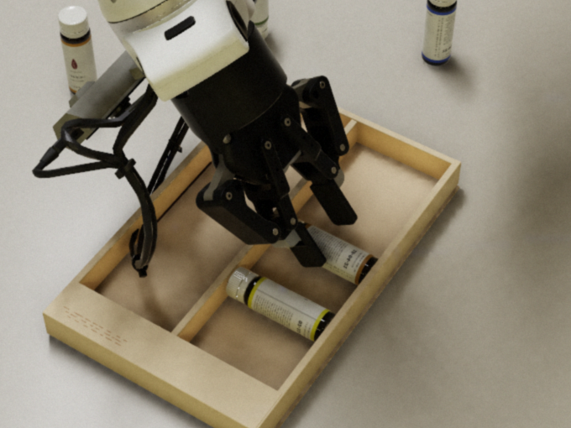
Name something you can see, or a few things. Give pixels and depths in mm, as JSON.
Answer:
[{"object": "white bottle", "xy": [432, 52], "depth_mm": 1148}]

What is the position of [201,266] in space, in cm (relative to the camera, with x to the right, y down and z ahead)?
(-6.1, 3.8, 102.2)

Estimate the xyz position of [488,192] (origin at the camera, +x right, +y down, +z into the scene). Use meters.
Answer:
(0.154, -0.016, 1.072)

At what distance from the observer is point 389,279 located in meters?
1.016

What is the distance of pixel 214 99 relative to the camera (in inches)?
36.25

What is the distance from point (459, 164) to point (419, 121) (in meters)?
0.079

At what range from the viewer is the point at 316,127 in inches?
40.38

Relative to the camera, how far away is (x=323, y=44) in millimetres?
1177

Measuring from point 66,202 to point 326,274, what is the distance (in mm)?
208

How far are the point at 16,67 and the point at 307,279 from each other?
32.5 cm

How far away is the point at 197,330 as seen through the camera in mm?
983

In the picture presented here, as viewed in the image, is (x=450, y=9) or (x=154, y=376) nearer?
(x=154, y=376)

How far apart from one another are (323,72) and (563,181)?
21.6 centimetres

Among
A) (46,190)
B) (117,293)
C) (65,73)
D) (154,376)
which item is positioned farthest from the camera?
(65,73)

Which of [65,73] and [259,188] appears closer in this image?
[259,188]

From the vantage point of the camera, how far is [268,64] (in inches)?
36.78

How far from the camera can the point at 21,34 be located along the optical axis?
1186mm

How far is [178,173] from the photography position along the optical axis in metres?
1.049
